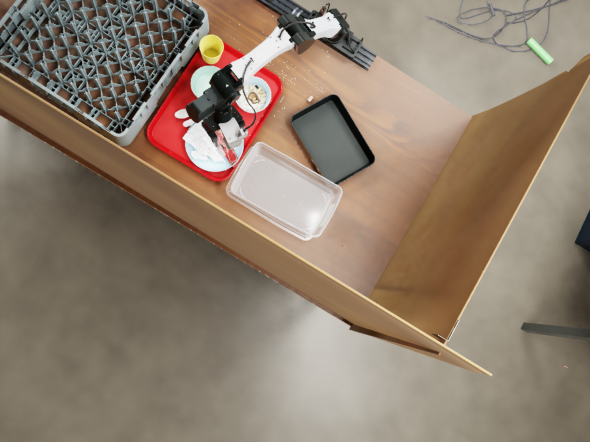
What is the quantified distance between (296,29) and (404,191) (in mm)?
669

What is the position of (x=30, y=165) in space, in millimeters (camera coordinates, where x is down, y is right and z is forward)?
(-238, -1132, 2609)

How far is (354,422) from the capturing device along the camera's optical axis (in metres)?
2.689

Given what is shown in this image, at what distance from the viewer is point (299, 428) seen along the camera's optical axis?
2.652 meters

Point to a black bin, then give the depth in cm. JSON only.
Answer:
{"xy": [338, 141], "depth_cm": 202.0}

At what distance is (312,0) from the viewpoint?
2880 millimetres

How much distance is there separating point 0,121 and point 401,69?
1.822 meters

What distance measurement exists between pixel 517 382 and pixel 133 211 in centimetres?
191.1

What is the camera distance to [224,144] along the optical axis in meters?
1.939

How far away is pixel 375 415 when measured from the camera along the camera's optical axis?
2706mm

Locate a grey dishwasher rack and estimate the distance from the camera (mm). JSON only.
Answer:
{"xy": [146, 108], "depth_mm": 1886}

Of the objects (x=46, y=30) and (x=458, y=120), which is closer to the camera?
(x=46, y=30)

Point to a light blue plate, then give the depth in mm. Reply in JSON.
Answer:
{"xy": [205, 163], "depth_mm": 1942}

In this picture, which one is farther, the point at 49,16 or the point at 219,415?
the point at 219,415

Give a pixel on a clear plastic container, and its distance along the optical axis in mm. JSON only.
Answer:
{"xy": [246, 180], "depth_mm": 1955}

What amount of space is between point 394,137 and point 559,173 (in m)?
1.322

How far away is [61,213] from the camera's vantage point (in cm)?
260.6

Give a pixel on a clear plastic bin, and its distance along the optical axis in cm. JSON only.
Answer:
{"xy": [286, 195], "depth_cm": 196.8}

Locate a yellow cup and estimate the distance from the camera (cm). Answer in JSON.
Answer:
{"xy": [212, 44], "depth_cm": 196.0}

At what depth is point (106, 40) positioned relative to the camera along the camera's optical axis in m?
1.925

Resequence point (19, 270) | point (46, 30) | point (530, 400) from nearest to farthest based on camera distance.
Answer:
point (46, 30), point (19, 270), point (530, 400)

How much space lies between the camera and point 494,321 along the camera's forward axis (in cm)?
283.6

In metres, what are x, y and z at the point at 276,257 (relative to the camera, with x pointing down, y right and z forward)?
(0.079, -0.039, 1.321)
